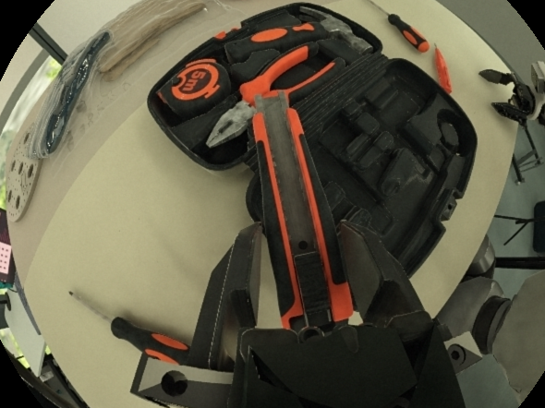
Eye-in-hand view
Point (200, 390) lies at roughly 2.7 cm from the camera.
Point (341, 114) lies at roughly 16.9 cm from the camera.
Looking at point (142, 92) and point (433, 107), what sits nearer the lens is point (433, 107).
